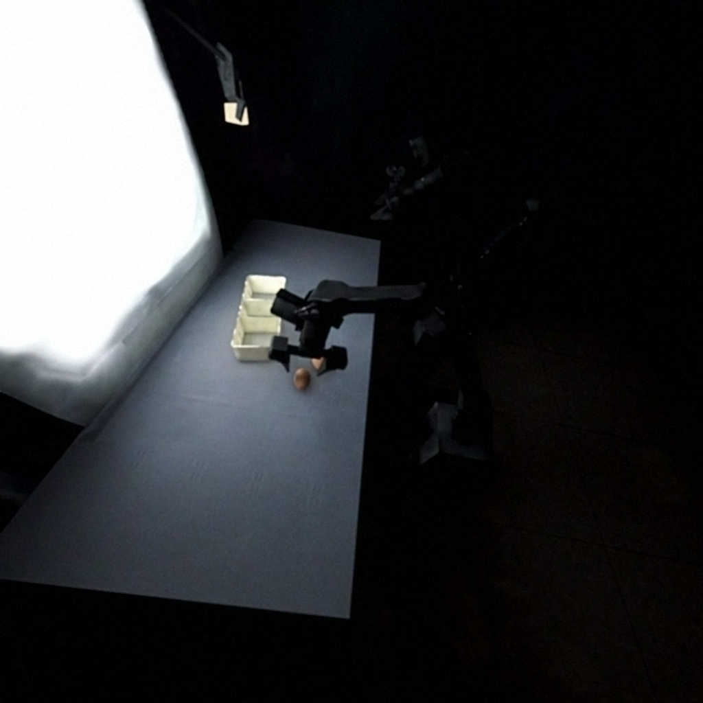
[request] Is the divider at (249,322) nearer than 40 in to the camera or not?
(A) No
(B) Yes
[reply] B
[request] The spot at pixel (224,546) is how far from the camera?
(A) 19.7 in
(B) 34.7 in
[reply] A
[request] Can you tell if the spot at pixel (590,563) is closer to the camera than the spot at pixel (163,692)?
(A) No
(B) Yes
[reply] A
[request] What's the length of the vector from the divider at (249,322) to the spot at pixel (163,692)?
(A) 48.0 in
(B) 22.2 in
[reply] A
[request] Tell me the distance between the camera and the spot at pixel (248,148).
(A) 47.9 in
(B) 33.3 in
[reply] A
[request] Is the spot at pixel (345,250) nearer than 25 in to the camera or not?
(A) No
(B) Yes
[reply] A
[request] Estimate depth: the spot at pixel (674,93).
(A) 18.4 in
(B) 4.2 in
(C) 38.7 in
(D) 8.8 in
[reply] C
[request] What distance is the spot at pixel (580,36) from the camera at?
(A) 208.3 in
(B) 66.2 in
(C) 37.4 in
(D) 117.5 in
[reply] C
